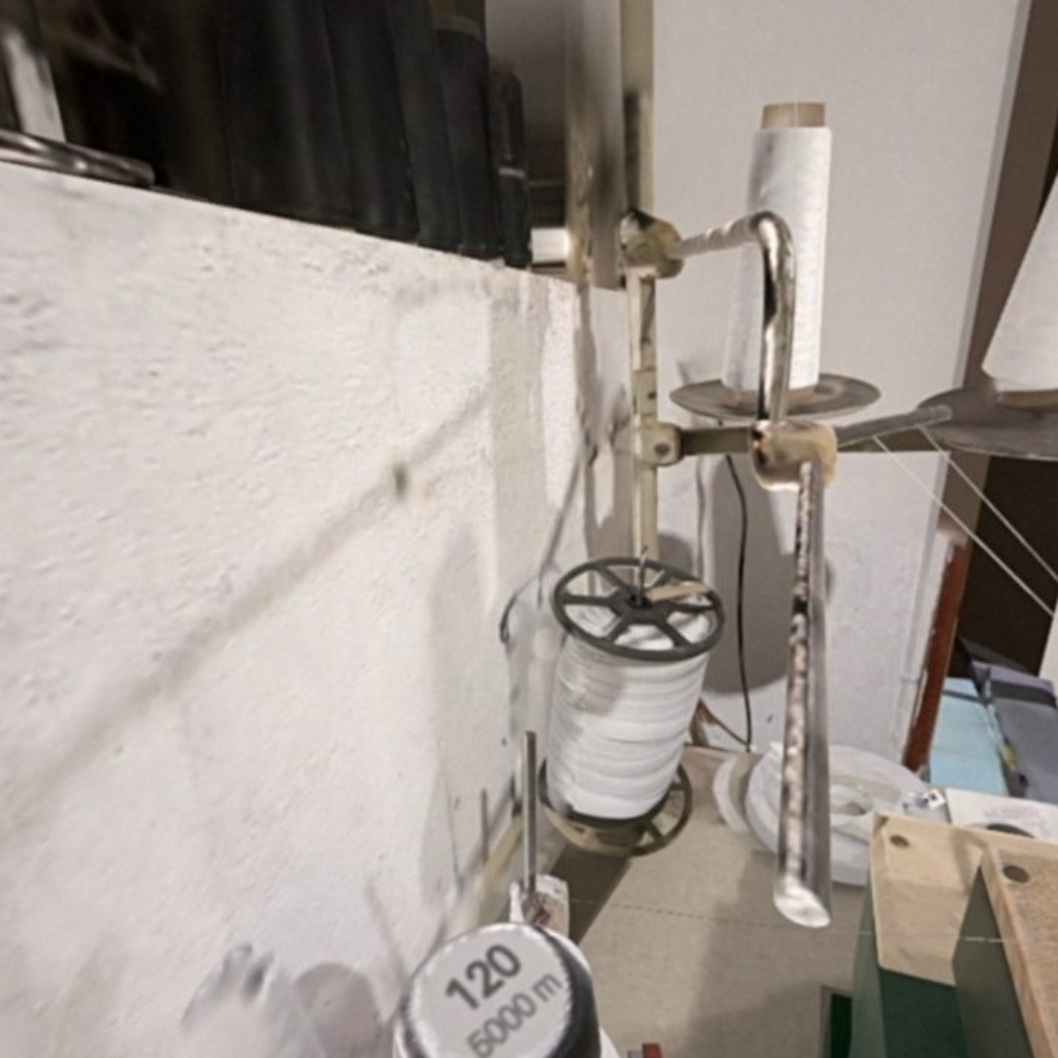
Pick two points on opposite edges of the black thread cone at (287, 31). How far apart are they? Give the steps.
Real span ≈ 3.9 cm
Opposite edges: (218, 43), (325, 25)
Span in the image = √((325 - 218)² + (43 - 25)²) = 109 px
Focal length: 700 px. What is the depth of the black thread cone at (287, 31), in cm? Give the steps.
Depth = focal length · real span / span in the image = 700 · 3.9 / 109 = 25.0 cm
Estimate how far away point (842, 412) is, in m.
0.454
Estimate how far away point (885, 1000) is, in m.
0.312
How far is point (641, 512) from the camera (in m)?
0.555
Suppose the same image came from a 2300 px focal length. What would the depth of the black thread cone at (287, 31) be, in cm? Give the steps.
Depth = focal length · real span / span in the image = 2300 · 3.9 / 109 = 82.3 cm
